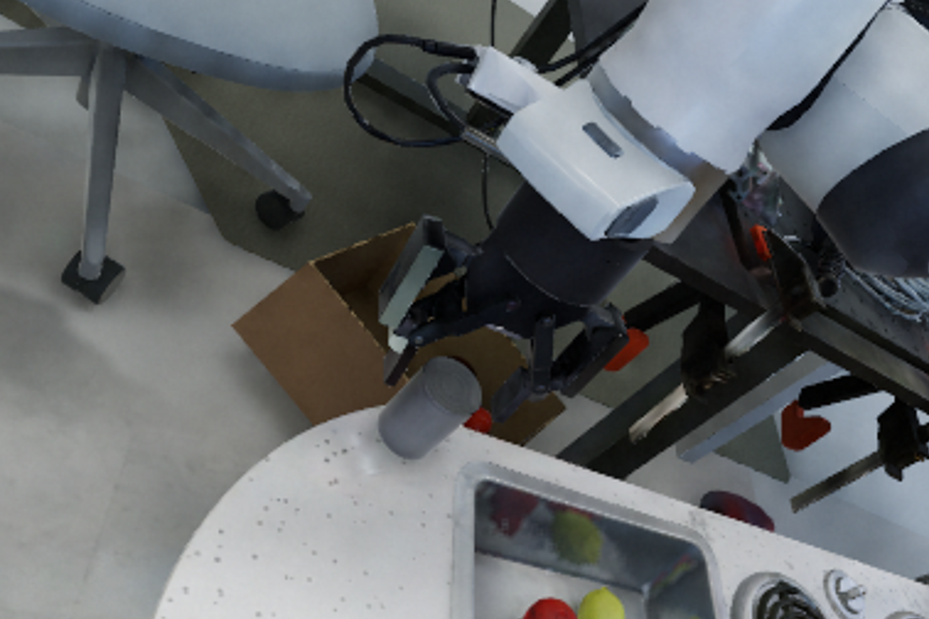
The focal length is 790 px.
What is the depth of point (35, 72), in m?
1.041
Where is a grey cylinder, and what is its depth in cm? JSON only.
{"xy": [428, 399], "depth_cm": 47.9}
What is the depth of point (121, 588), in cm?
90.1
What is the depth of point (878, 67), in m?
0.368
